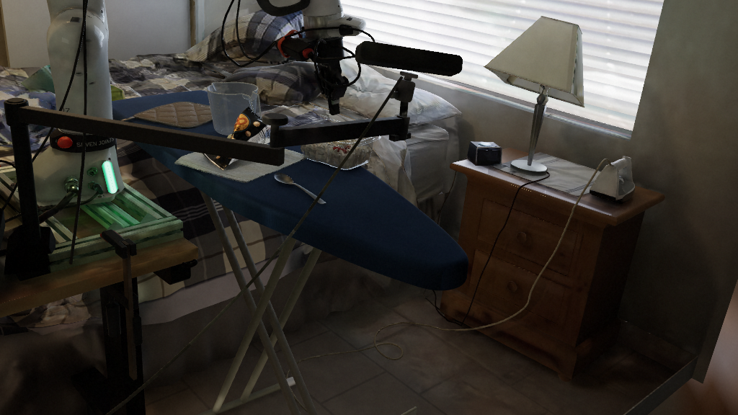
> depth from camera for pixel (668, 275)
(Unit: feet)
8.0ft.
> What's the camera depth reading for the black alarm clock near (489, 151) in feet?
8.0ft.
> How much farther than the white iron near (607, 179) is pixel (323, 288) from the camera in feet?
1.4ft.
